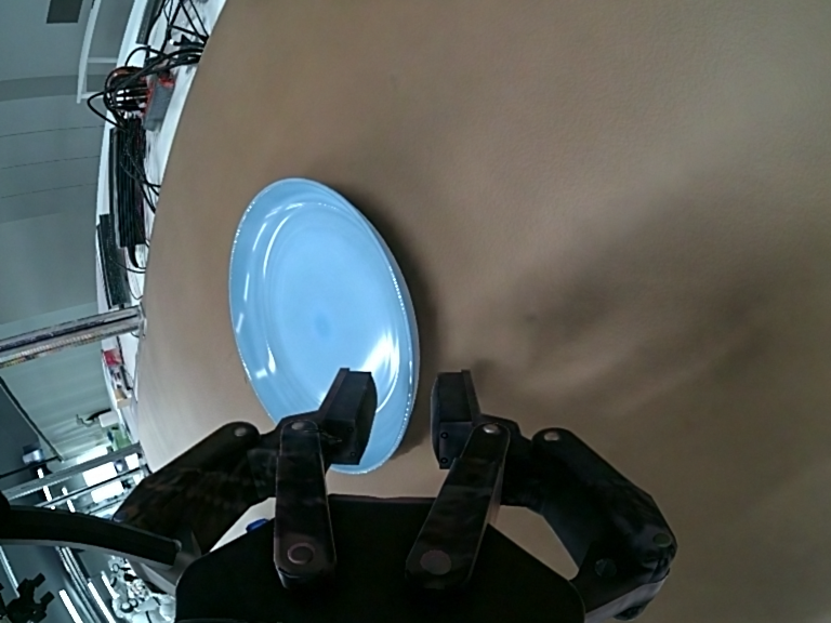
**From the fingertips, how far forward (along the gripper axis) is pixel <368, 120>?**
Pixel <368, 120>: 65 millimeters.

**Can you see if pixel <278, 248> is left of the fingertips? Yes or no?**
yes

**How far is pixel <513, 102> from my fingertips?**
I'd put it at 139 millimeters.

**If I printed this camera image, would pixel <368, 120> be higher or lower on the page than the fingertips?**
Pixel <368, 120> is higher in the camera image.

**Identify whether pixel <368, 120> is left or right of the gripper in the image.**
Left, I think.

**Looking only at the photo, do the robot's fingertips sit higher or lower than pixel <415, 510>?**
In the photo, the robot's fingertips appear higher than pixel <415, 510>.

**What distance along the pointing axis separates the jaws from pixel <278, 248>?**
Close to 118 millimeters.

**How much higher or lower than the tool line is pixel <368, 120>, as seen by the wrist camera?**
Should be 134 millimeters up.

